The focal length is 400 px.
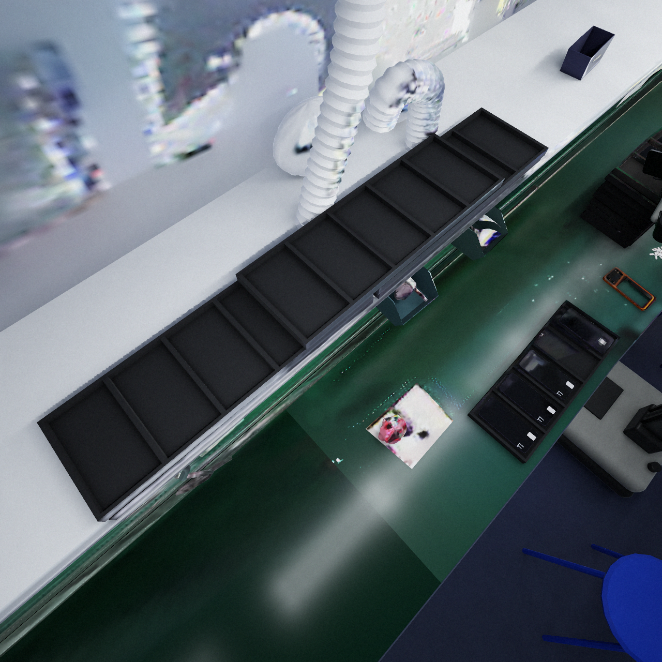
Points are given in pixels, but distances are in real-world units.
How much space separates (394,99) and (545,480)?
1.772 metres

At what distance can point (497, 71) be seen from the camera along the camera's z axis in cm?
108.9

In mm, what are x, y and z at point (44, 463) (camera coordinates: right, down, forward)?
(-449, 208, 630)

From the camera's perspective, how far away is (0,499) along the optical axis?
60.6 cm

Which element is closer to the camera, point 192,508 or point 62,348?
point 62,348

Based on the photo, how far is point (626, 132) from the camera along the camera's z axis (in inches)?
68.81

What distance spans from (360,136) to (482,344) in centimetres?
73.3

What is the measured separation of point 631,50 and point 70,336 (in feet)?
5.249

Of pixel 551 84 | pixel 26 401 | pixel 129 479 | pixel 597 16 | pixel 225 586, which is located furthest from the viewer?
pixel 597 16

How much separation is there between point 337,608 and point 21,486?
74.8 centimetres

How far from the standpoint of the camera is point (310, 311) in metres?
0.696

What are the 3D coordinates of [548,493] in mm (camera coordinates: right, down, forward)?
(980, 731, 1806)

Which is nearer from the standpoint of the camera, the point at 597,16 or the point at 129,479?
the point at 129,479

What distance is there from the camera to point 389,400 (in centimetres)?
120.7

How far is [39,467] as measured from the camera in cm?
62.7

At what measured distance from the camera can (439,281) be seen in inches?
54.99

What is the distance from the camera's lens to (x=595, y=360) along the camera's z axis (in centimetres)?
126.0
